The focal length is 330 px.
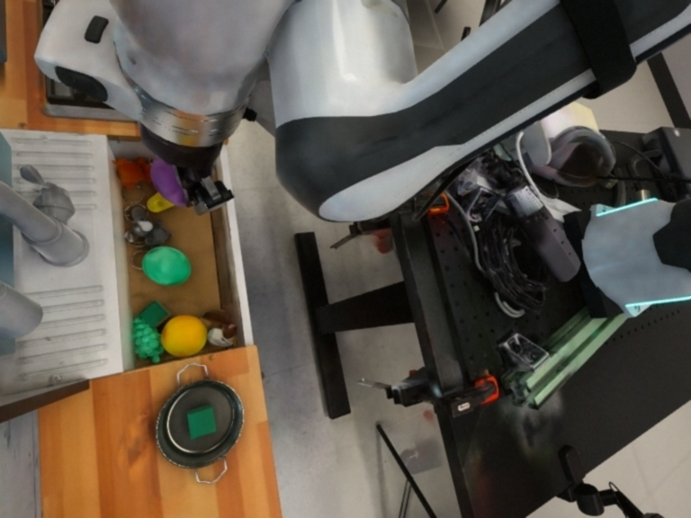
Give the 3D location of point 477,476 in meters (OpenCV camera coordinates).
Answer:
(0.170, 0.280, 0.431)

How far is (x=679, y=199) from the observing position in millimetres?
790

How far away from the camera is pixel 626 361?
613mm

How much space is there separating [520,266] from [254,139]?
992mm

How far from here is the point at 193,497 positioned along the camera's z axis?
16.36 inches

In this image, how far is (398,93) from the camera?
16.1 centimetres

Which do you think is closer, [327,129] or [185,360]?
[327,129]

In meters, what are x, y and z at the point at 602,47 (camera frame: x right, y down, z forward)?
(0.093, -0.076, 0.121)

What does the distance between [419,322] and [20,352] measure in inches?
18.96

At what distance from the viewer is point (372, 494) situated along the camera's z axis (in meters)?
1.074

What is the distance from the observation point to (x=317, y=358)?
1102mm

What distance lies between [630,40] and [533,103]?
0.036 meters

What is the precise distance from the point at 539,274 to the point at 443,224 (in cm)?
20.2

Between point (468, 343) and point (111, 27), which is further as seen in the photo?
point (468, 343)

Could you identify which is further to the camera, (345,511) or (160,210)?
(345,511)

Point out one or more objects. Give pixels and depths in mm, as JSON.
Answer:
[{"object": "green rounded toy", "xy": [169, 270], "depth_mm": 495}, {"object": "dark pot", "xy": [176, 431], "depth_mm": 423}, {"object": "tap spout", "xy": [42, 226], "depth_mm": 328}, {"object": "green block", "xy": [154, 310], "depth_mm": 508}, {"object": "yellow rounded toy", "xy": [186, 342], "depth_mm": 482}, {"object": "brown white plush toy", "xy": [212, 318], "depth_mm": 511}]

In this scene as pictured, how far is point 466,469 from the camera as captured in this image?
1.399ft

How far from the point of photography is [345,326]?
0.906 m
